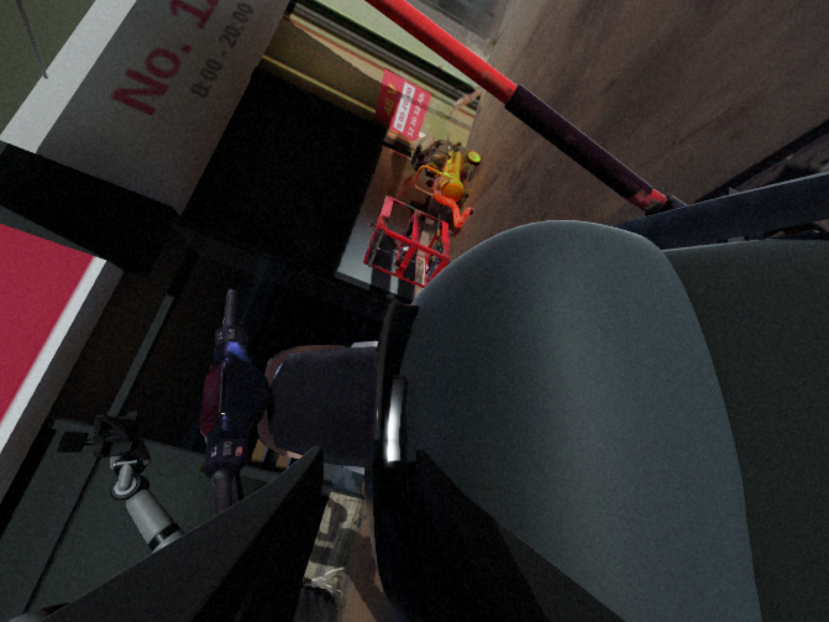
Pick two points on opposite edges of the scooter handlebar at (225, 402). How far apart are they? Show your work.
Real size ≈ 16.5 cm
Endpoints: (202, 400), (266, 407)
Apparent size = √((266 - 202)² + (407 - 400)²) = 64 px
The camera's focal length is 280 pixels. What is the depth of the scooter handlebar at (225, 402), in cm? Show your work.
Distance from the camera = focal length · real size / apparent size = 280 · 16.5 / 64 = 72.2 cm
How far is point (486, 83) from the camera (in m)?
0.579
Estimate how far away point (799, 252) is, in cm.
11.6
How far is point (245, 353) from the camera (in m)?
0.824
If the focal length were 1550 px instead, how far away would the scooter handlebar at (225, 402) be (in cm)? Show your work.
Distance from the camera = focal length · real size / apparent size = 1550 · 16.5 / 64 = 399.6 cm
